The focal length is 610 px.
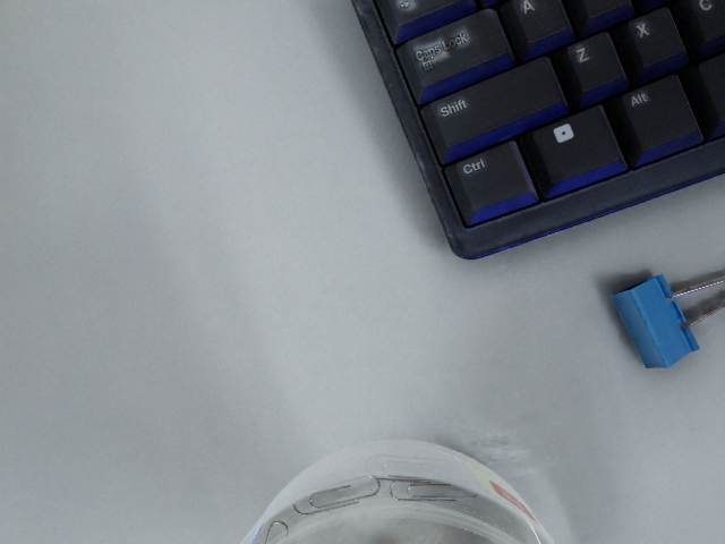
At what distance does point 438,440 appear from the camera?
0.640 ft

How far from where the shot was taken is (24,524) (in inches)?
7.91

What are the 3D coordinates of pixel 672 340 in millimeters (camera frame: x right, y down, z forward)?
(95, 21, 186)

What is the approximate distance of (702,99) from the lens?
178 millimetres

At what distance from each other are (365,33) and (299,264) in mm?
76

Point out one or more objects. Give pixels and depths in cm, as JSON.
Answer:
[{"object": "blue clip", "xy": [642, 299], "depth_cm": 18.5}]

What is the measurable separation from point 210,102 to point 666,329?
0.547 ft

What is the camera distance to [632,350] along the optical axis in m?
0.194

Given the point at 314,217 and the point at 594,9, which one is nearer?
the point at 594,9

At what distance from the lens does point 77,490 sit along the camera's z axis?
0.201m

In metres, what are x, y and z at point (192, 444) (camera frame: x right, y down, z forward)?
(-0.056, 0.057, 0.200)

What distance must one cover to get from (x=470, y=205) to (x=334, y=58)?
0.245ft

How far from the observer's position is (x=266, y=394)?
200mm

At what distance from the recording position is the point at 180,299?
0.205 metres

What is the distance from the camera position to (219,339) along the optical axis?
7.98 inches

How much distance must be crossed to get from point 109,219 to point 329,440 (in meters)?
0.106

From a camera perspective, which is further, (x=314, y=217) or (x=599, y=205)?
(x=314, y=217)
